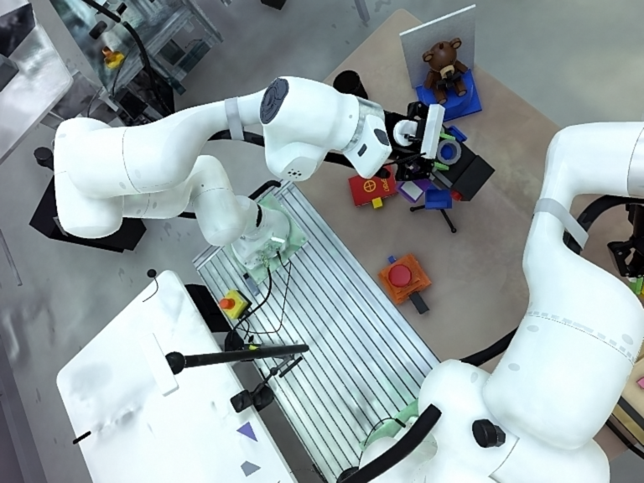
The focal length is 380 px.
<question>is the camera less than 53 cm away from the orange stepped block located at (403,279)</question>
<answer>No</answer>
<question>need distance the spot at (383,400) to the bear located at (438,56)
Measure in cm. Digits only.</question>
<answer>91.8</answer>
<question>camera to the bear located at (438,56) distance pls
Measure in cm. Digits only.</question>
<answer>89.1</answer>
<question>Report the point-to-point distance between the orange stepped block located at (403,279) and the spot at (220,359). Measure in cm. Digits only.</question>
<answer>46.0</answer>
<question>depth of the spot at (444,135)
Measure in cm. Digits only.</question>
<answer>69.1</answer>
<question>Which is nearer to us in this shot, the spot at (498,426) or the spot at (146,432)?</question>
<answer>spot at (498,426)</answer>
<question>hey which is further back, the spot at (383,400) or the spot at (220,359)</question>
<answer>spot at (383,400)</answer>
